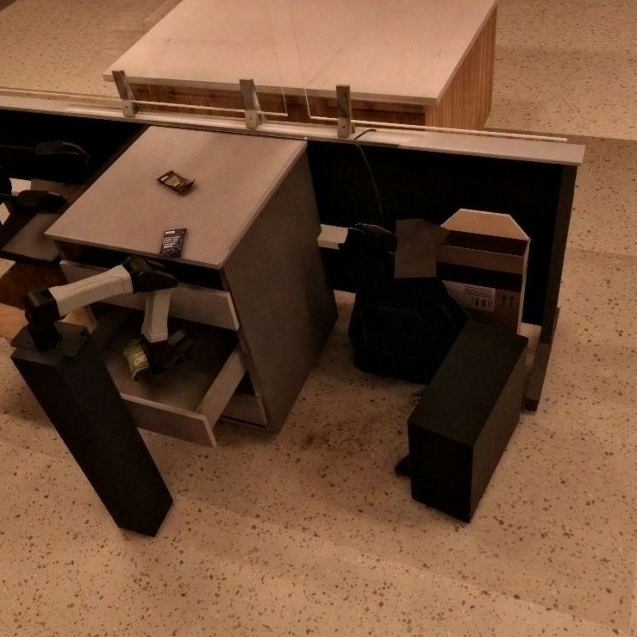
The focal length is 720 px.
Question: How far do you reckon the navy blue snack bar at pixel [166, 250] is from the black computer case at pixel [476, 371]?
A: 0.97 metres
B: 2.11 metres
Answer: A

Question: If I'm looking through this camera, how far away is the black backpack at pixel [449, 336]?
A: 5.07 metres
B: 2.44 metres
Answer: B

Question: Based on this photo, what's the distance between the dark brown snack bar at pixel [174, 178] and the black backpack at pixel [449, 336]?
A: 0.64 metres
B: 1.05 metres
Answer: B

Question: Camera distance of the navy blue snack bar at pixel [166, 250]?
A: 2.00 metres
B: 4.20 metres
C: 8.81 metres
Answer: A

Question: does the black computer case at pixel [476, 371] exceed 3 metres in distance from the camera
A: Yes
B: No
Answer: B

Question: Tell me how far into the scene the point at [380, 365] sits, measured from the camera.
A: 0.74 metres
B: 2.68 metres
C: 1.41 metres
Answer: B

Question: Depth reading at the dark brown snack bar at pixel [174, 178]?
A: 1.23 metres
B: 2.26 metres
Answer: B

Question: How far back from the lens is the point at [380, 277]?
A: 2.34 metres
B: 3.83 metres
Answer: A

